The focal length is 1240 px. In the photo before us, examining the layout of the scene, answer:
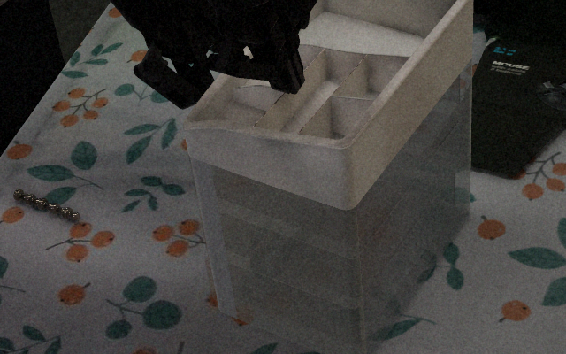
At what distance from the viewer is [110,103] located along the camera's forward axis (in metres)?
1.359

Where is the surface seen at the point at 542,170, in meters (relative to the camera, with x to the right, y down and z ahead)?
(0.254, -0.007, 1.218)

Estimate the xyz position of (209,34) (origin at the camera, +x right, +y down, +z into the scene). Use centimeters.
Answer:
(-6.5, -12.6, 110.0)

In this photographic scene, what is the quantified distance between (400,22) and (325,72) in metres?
0.088

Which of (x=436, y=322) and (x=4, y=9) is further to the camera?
(x=4, y=9)

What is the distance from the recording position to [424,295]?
3.649 ft

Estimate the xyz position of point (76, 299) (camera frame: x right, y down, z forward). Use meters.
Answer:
(-0.190, 0.113, 1.147)

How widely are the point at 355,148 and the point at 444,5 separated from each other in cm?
19.8

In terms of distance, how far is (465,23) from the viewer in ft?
3.345

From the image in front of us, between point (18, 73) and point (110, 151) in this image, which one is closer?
point (110, 151)

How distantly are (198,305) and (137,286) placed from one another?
65mm

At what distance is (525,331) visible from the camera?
3.515 feet

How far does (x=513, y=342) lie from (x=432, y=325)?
0.071m

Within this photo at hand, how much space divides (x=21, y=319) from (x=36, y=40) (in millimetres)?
544

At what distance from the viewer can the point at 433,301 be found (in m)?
1.106

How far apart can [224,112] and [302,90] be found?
6.7 centimetres

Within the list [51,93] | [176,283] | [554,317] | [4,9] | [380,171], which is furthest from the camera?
[4,9]

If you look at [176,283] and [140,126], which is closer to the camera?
[176,283]

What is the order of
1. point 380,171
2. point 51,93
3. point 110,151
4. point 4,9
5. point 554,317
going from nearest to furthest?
point 380,171 < point 554,317 < point 110,151 < point 51,93 < point 4,9

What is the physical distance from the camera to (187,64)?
1.107 m

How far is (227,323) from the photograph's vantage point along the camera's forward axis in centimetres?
110.9

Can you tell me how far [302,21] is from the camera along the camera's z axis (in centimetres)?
94.8

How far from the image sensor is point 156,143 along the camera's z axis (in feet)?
4.270
